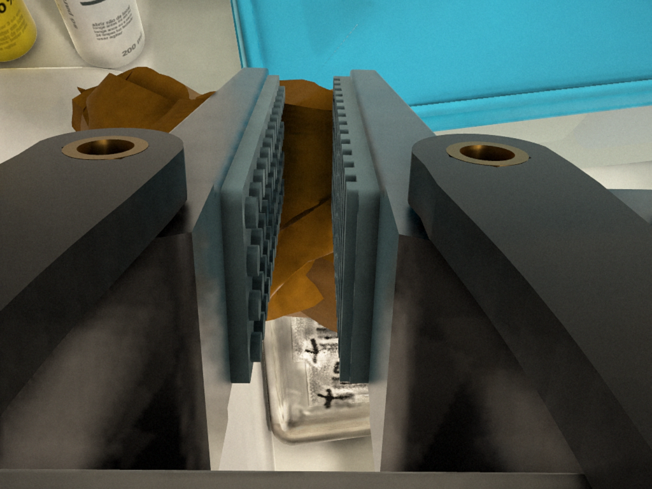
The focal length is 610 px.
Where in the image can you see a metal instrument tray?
(281, 375)

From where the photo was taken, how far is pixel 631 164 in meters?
0.451

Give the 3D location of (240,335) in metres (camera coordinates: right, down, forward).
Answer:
(-0.009, 0.009, 0.062)

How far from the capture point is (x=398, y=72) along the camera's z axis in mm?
301

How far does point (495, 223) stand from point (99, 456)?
3.7cm

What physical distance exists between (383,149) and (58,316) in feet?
0.140

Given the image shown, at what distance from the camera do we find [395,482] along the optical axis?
0.91 inches

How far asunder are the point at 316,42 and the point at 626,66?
6.36 inches

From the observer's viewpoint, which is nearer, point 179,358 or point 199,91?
point 179,358

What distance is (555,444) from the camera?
50 millimetres

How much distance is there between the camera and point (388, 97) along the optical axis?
0.289 feet

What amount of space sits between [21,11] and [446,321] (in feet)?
1.438

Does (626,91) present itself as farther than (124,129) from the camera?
Yes

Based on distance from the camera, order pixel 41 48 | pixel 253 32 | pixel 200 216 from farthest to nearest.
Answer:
pixel 41 48, pixel 253 32, pixel 200 216

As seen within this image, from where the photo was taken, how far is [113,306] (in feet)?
0.144

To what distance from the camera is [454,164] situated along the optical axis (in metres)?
0.043

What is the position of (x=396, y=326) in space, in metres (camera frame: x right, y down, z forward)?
(0.005, 0.006, 0.046)

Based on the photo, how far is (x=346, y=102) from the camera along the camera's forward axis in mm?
89
